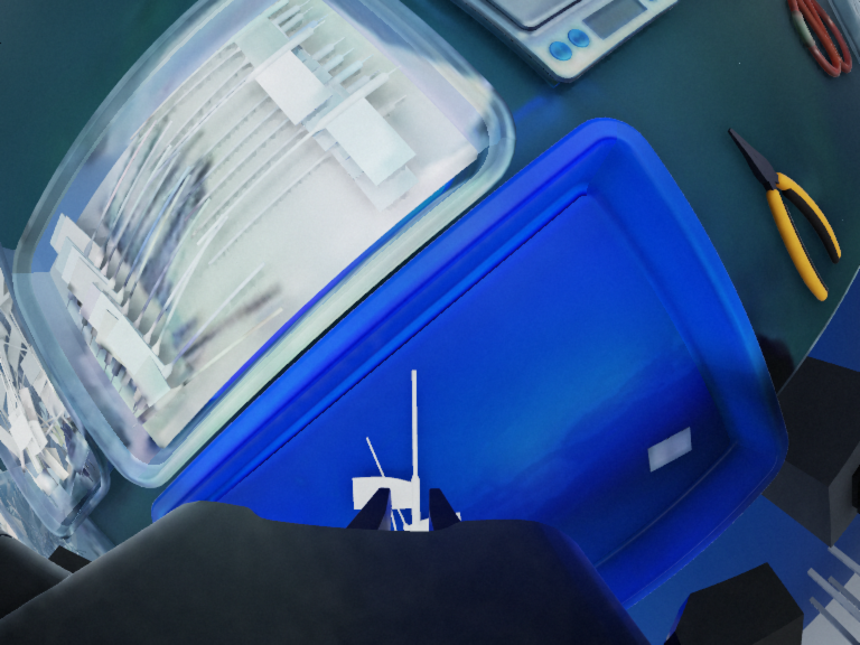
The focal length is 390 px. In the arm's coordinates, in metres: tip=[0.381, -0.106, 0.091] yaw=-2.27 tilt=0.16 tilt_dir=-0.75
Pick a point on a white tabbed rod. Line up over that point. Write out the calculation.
White tabbed rod: at (351, 115)
Spot straight below the gripper: (413, 454)
Offset right in the image ≈ -0.016 m
Offset up in the image ≈ 0.131 m
Image right, in the arm's axes = (cos(yaw), sin(yaw)) = (cos(-2.27), sin(-2.27)) = (-0.644, -0.765)
Image up, in the arm's axes = (-sin(yaw), cos(yaw)) = (0.765, -0.644)
Move = offset right × image right + offset up × image up = -0.016 × (-0.644, -0.765) + 0.131 × (0.765, -0.644) = (0.111, -0.072) m
New position = tip + move = (0.381, -0.106) + (0.111, -0.072) = (0.492, -0.178) m
Length of the move = √(0.111² + (-0.072)²) = 0.132 m
Lined up to begin with (within 0.02 m)? 0.132 ≥ 0.02, so no
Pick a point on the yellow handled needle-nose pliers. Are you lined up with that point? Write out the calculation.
Yellow handled needle-nose pliers: at (785, 218)
Spot straight below the gripper: (413, 454)
Offset right in the image ≈ 0.215 m
Offset up in the image ≈ 0.122 m
Image right, in the arm's axes = (cos(yaw), sin(yaw)) = (cos(-2.27), sin(-2.27)) = (-0.644, -0.765)
Image up, in the arm's axes = (-sin(yaw), cos(yaw)) = (0.765, -0.644)
Move = offset right × image right + offset up × image up = 0.215 × (-0.644, -0.765) + 0.122 × (0.765, -0.644) = (-0.045, -0.243) m
New position = tip + move = (0.381, -0.106) + (-0.045, -0.243) = (0.336, -0.349) m
Length of the move = √((-0.045)² + (-0.243)²) = 0.247 m
Lined up (within 0.02 m)? 0.247 ≥ 0.02, so no
